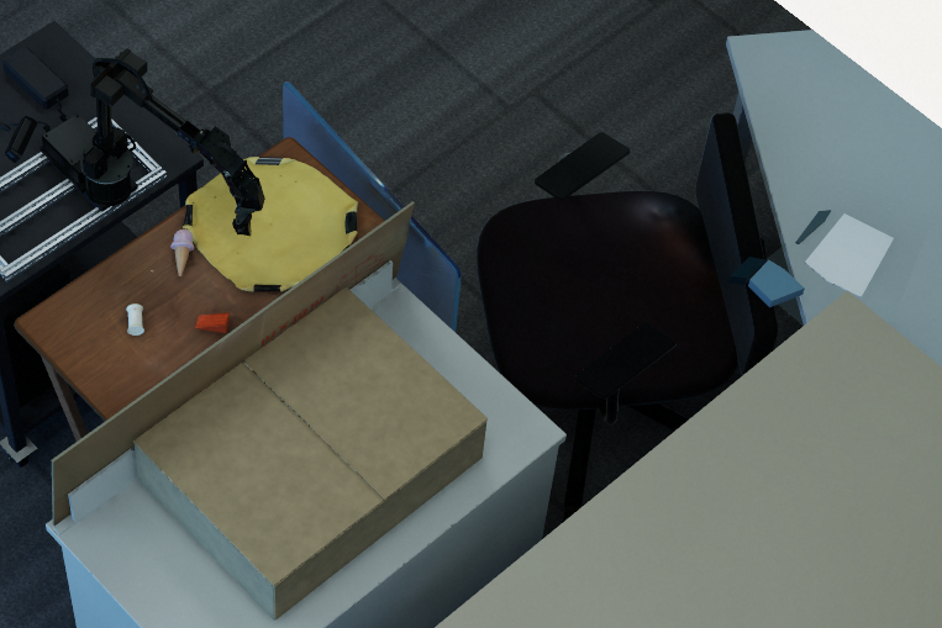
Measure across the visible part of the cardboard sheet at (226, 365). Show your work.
Real size ≈ 82.4 cm
Endpoints: (51, 493), (408, 233)
Size in the image = √((408 - 51)² + (493 - 233)²) = 442 px
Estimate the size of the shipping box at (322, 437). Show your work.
Real size ≈ 52.0 cm
Endpoints: (195, 538), (423, 358)
Size in the image = √((423 - 195)² + (538 - 358)²) = 290 px
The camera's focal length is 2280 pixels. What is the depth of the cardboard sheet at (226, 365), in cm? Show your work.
Distance from the camera = focal length · real size / size in the image = 2280 · 82.4 / 442 = 425.0 cm
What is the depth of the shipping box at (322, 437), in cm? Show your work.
Distance from the camera = focal length · real size / size in the image = 2280 · 52.0 / 290 = 408.8 cm
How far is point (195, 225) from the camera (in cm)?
427.8
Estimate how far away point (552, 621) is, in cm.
379.3
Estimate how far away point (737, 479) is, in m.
3.953
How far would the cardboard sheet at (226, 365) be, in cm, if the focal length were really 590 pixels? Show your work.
Distance from the camera = focal length · real size / size in the image = 590 · 82.4 / 442 = 110.0 cm
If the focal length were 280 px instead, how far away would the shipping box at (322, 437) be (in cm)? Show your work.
Distance from the camera = focal length · real size / size in the image = 280 · 52.0 / 290 = 50.2 cm
